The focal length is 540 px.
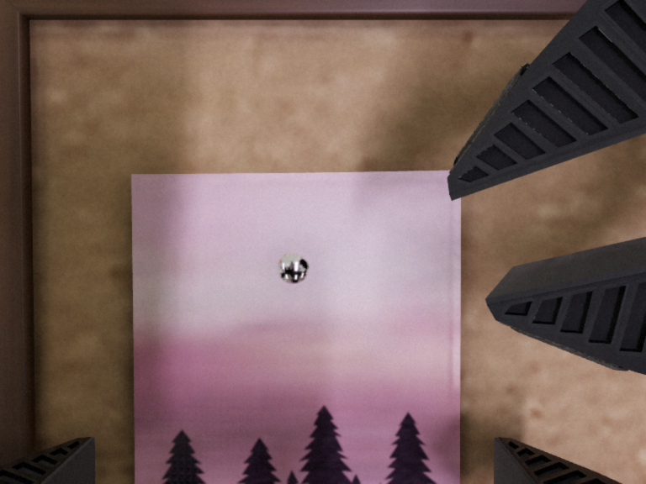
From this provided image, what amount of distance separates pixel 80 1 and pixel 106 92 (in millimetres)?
27

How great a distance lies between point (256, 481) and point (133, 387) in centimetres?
4.9

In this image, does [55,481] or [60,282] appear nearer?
[55,481]

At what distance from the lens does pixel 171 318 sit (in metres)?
0.168

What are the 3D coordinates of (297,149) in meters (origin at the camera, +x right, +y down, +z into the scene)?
(-0.008, -0.029, 0.169)

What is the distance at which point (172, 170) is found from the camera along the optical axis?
169 mm

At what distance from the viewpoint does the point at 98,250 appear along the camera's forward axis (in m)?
0.170

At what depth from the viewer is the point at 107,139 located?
0.169m

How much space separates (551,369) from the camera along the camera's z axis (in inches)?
6.72

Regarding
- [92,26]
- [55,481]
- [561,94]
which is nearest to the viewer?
[561,94]

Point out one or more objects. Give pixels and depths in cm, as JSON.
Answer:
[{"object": "silver thumbtack", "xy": [298, 265], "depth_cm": 16.6}]

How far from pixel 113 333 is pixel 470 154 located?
12.6 centimetres

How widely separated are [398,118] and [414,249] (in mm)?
41

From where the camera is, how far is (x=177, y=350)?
0.552 ft

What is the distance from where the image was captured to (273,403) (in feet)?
0.559

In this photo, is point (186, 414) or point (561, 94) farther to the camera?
point (186, 414)

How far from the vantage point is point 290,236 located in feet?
0.553

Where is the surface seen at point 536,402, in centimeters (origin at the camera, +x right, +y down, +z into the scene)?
(6.7, 5.0, 17.1)
